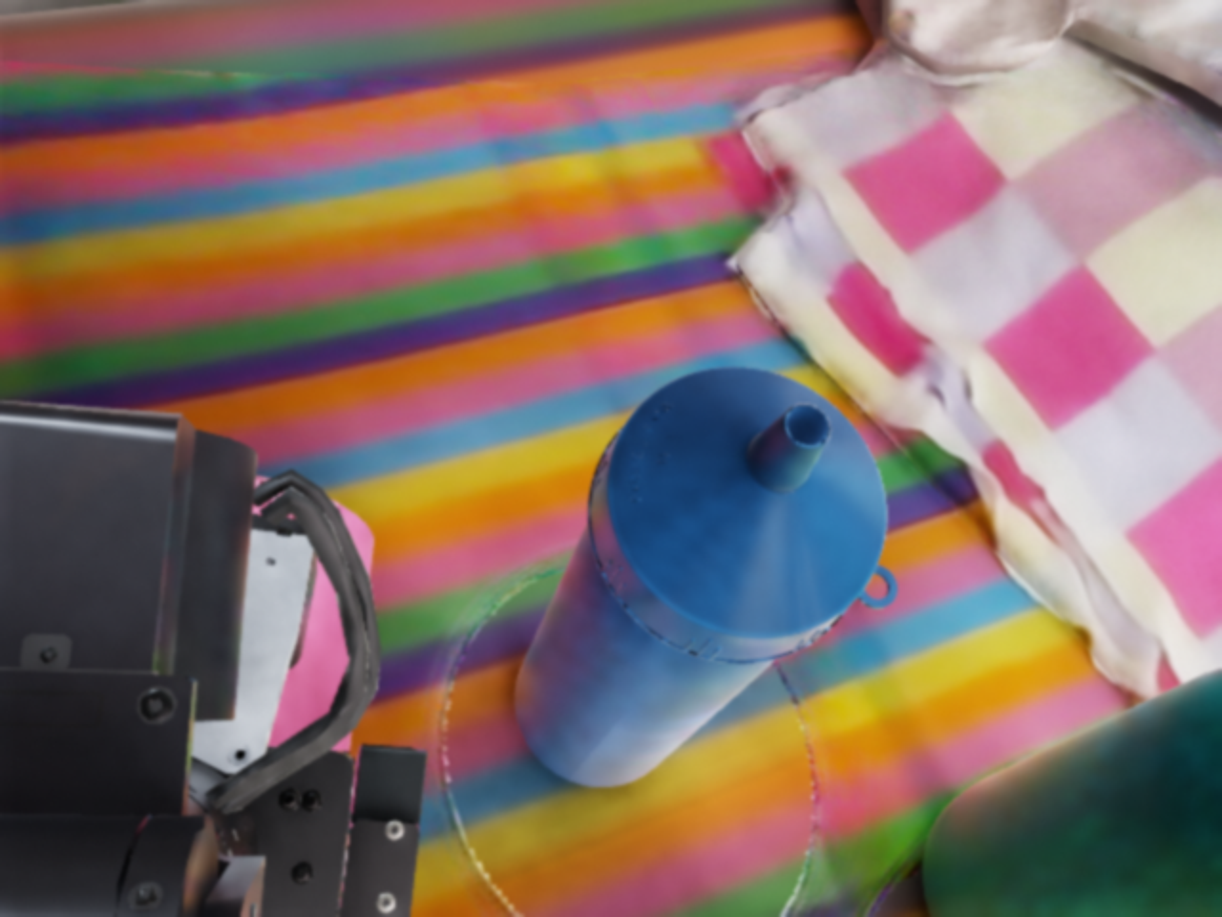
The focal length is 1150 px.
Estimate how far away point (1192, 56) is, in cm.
62.0
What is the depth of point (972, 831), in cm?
46.2
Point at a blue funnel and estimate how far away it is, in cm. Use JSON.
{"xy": [776, 474], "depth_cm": 29.1}
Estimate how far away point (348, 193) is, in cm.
61.7
